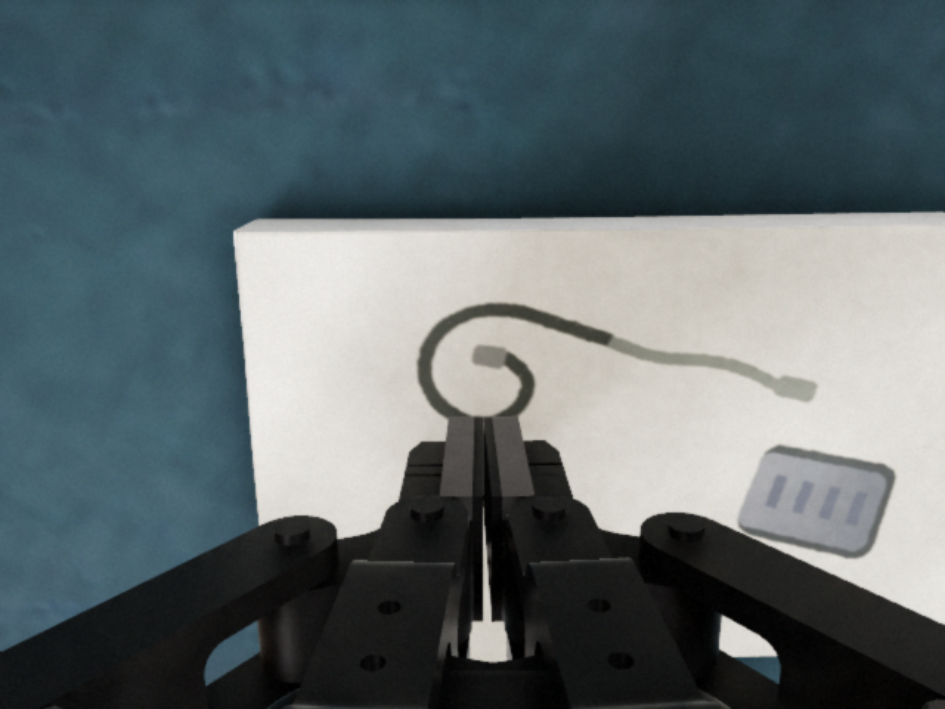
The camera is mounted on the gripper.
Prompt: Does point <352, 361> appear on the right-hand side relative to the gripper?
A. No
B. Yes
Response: A. No

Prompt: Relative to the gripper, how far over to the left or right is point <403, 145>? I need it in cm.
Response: left: 1.8 cm

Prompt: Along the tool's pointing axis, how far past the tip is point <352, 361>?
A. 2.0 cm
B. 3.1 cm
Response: B. 3.1 cm

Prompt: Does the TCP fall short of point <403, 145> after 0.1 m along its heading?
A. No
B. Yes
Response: A. No

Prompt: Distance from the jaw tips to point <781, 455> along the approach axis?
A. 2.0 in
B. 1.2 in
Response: B. 1.2 in

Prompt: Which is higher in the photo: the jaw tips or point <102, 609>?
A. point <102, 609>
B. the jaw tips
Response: B. the jaw tips

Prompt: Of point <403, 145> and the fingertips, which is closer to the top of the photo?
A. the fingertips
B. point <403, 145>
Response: B. point <403, 145>

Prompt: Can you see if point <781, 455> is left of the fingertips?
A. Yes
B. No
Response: B. No

